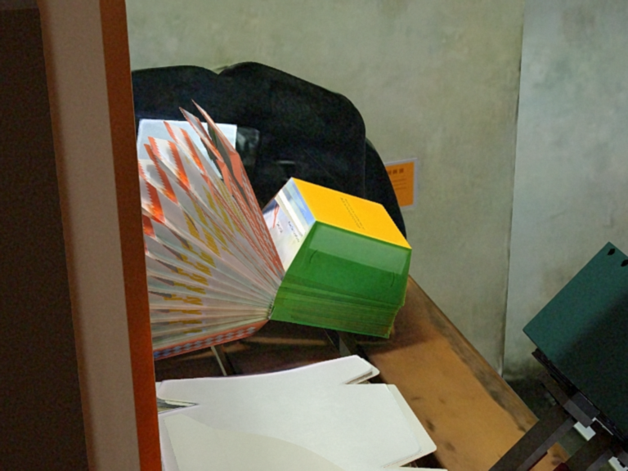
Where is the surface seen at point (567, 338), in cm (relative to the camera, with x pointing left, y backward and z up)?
(-14.4, -66.2, -5.9)

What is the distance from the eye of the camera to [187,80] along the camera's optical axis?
119.2 cm

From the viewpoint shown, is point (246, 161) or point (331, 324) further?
point (246, 161)

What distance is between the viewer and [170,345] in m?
0.919

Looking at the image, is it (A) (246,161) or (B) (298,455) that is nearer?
(B) (298,455)

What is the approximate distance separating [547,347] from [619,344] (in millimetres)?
42

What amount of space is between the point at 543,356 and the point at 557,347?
1.0 centimetres

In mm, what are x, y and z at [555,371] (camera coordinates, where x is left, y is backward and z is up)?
(-140, -676, -79)

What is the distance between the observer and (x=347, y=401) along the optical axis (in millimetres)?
858

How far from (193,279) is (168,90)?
1.050 feet

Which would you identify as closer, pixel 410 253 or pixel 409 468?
pixel 409 468

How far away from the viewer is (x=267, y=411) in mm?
846

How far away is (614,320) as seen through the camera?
0.661 meters

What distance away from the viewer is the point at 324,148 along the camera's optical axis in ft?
3.962

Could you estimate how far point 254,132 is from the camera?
1.158 meters

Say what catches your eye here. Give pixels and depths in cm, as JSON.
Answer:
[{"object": "flattened white carton", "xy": [376, 433], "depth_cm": 81.8}]

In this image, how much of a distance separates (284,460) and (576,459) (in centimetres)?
19.4

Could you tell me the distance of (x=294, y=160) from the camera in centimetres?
116.2
